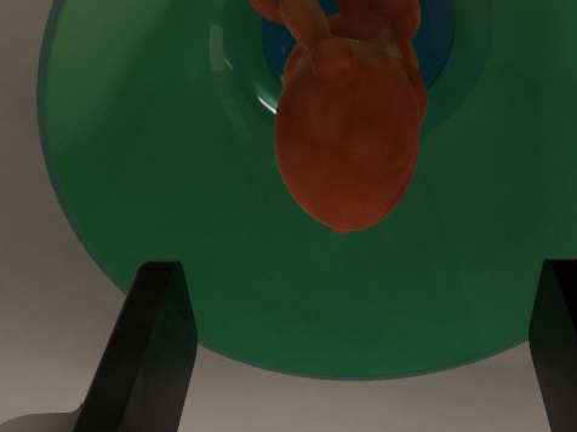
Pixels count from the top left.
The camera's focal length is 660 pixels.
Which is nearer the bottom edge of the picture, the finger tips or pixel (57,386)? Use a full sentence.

Pixel (57,386) is closer to the bottom edge than the finger tips.

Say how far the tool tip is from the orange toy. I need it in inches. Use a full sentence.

The orange toy lies roughly 1.7 in from the fingertips.

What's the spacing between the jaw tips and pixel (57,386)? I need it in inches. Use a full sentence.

Measured from the fingertips, pixel (57,386) is 10.0 in away.

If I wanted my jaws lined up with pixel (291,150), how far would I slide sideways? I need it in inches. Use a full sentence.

In the left-right direction, pixel (291,150) is displaced from the claw by 0.6 in left.

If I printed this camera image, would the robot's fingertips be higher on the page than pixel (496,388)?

Yes.

